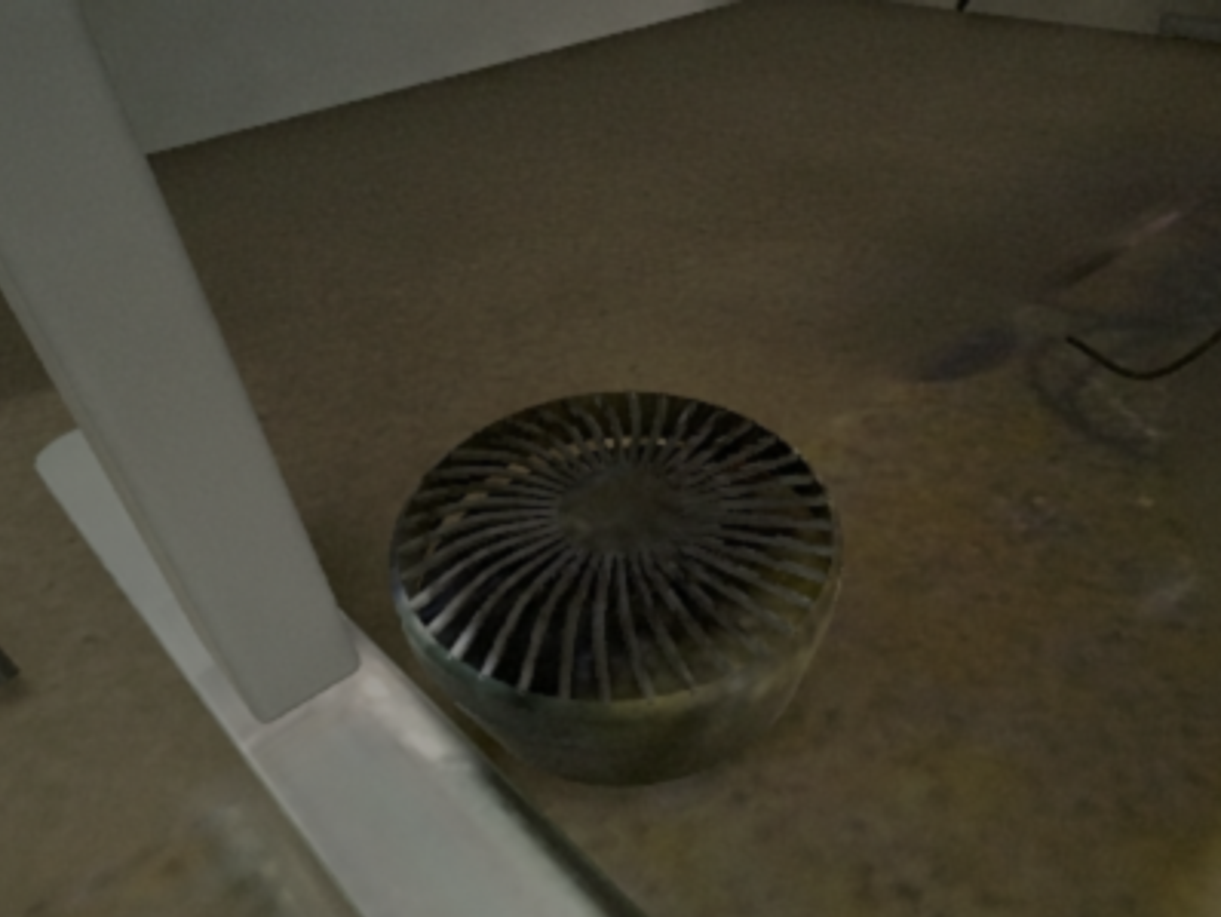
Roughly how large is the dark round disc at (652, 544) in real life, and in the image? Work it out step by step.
Actual size ≈ 20.0 cm
Edges: (475, 722), (768, 429)
Size in pixels = √((768 - 475)² + (722 - 429)²) = 414 px
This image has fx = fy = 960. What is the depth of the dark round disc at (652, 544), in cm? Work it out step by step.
Distance from the camera = focal length × actual size / size in pixels = 960 × 20.0 / 414 = 46.4 cm
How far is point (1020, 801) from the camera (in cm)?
40.9
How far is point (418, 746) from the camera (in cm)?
40.8
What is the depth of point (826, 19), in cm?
162.5
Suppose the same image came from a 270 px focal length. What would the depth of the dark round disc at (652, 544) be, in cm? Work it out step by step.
Distance from the camera = focal length × actual size / size in pixels = 270 × 20.0 / 414 = 13.0 cm
